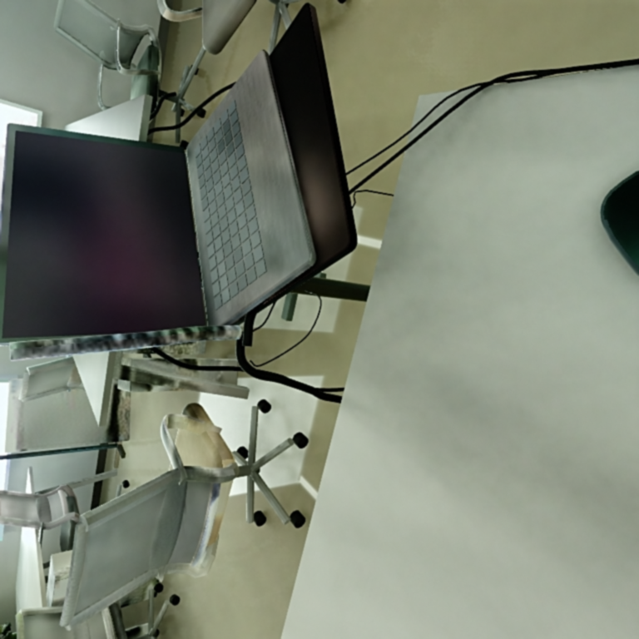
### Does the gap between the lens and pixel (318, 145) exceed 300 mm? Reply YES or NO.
YES.

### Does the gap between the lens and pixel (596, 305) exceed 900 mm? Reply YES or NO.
NO.

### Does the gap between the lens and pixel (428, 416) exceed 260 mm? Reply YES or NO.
YES.

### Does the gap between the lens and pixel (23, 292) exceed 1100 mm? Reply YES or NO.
NO.

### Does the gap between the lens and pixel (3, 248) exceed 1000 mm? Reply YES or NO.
NO.

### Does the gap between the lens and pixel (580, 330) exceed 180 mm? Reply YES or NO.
YES.

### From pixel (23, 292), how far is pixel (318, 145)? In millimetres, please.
366 mm.

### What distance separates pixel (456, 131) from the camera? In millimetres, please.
488 mm.

